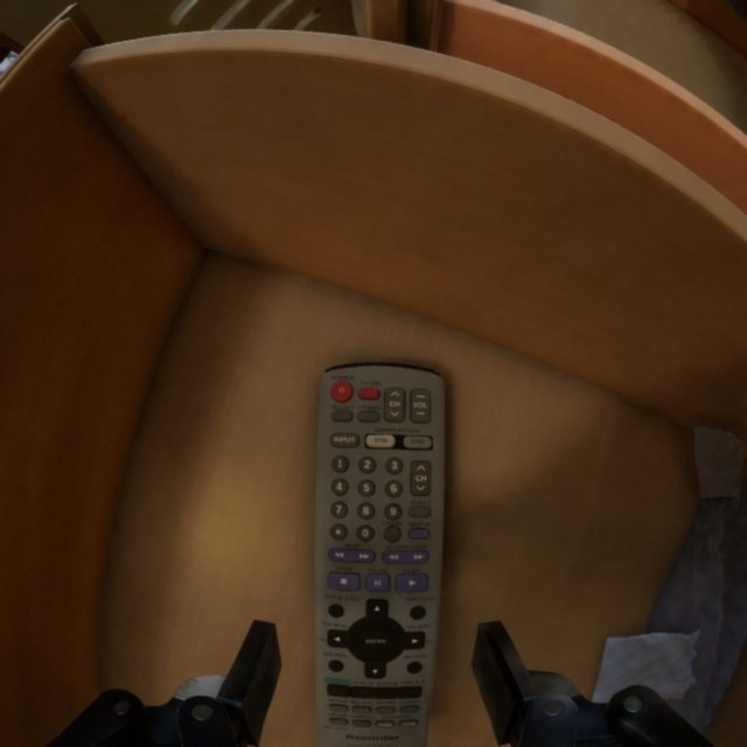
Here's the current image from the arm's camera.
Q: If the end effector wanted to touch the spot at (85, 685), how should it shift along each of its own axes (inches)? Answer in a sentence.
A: The TCP reaches the spot at (85, 685) after a tool-frame translation of 7.2 in to the left, 4.3 in down and 0.9 in forward.
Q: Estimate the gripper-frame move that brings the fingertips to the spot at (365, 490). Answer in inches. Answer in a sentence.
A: Measured from the fingertips in gripper coordinates, the spot at (365, 490) lies 0.2 in to the left, 1.6 in up and 1.5 in forward.
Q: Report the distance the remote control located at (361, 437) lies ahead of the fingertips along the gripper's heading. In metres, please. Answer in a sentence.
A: The forward offset of the remote control located at (361, 437) from the gripper's fingertips along the tool axis is 0.045 m.
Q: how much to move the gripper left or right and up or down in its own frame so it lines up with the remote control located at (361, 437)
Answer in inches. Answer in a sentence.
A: The in-plane displacement from the gripper axis to the remote control located at (361, 437) amounts to 0.2 in to the left and 2.4 in up.
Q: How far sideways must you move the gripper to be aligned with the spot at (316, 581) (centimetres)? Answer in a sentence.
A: The lateral move that lines the hand up with the spot at (316, 581) is 2.4 cm to the left.
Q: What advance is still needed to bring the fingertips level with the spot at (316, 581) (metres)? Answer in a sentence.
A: The fingertips would draw even with the spot at (316, 581) after a forward move of 0.032 m.
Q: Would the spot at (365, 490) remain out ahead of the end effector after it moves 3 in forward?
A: no
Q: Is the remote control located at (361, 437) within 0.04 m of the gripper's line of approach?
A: no
